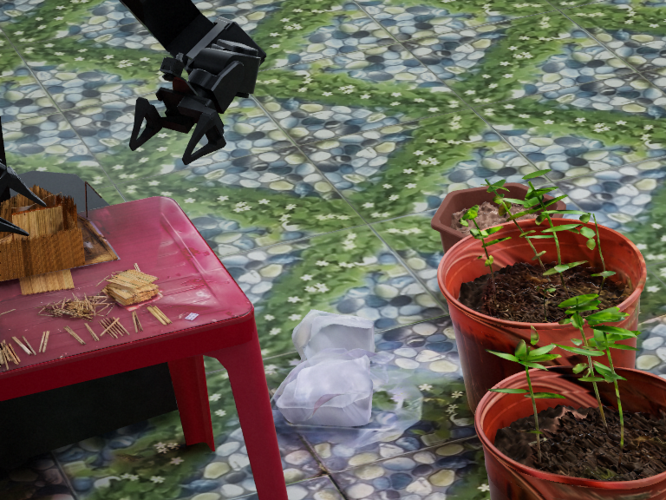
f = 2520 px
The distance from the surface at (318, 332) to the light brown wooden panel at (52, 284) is 0.73 m.
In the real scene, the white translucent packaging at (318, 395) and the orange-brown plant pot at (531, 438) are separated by 0.52 m, point to point.
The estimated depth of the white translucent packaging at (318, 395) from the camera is 4.27 m.
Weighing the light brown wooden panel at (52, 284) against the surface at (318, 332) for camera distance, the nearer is the light brown wooden panel at (52, 284).
